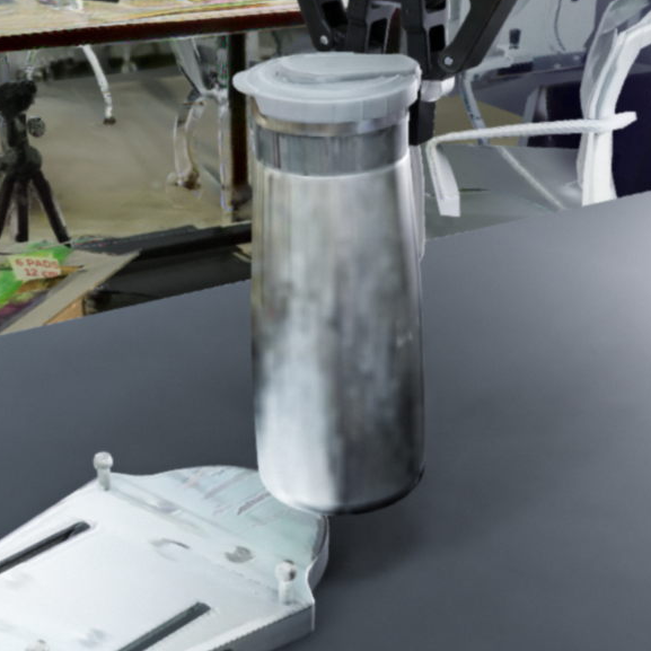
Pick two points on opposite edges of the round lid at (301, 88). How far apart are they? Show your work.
Real size ≈ 8.9 cm
Edges: (234, 88), (419, 88)
Apparent size = 419 − 234 = 185 px
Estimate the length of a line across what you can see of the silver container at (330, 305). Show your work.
Real size ≈ 8.9 cm
Edges: (251, 306), (421, 305)
Apparent size = √((421 − 251)² + (306 − 305)²) = 170 px
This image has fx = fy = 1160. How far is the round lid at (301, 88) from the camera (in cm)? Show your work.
Distance = focal length × real size ÷ apparent size = 1160 × 8.9 ÷ 185 = 55.8 cm
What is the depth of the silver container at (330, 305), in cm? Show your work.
Distance = focal length × real size ÷ apparent size = 1160 × 8.9 ÷ 170 = 60.7 cm
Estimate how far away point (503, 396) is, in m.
0.896
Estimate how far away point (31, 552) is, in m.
0.673
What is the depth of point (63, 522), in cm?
69.4
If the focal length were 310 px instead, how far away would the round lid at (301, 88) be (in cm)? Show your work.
Distance = focal length × real size ÷ apparent size = 310 × 8.9 ÷ 185 = 14.9 cm
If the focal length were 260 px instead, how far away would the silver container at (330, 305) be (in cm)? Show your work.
Distance = focal length × real size ÷ apparent size = 260 × 8.9 ÷ 170 = 13.6 cm
